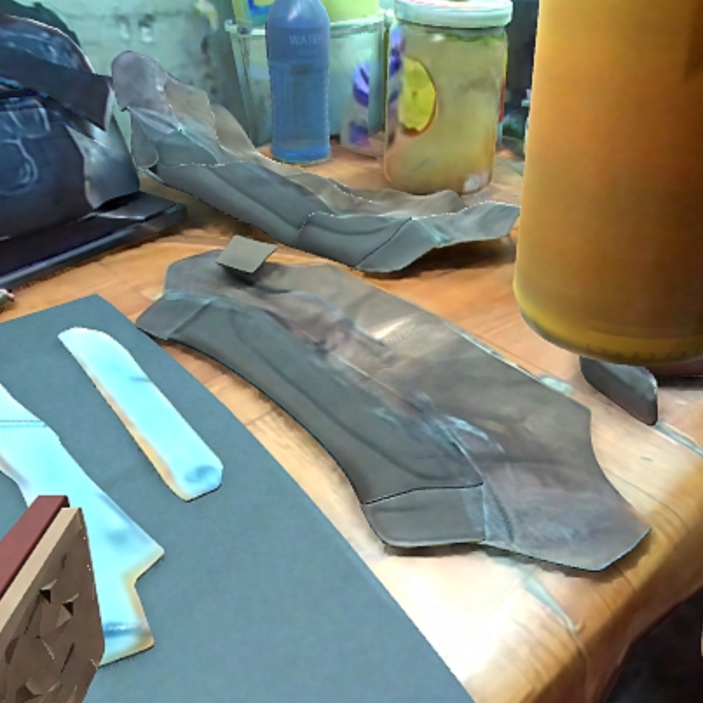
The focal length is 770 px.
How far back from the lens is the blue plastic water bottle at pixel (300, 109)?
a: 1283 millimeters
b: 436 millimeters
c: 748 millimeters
c: 748 millimeters
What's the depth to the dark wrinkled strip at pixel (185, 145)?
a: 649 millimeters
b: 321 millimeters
a: 649 millimeters
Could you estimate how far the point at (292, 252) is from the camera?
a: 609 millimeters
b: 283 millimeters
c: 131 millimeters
a: 609 millimeters
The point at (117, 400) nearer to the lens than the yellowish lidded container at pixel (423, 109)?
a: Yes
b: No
a: Yes
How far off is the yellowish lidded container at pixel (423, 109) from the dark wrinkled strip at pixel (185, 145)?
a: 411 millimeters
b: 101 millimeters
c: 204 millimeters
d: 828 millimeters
c: 204 millimeters
